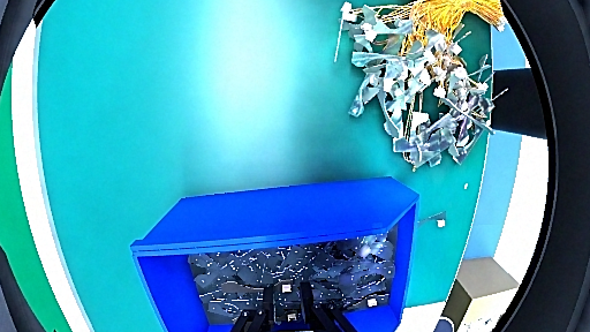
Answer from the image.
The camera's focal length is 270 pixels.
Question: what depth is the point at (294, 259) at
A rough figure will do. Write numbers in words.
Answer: Twenty centimetres.

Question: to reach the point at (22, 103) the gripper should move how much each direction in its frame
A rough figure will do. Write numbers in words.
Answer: Left twenty-seven centimetres; up seventeen centimetres; forward four centimetres.

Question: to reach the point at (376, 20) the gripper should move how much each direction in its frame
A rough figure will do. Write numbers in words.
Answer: Right six centimetres; up twenty centimetres; forward one centimetre.

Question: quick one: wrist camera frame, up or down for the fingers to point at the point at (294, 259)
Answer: Up.

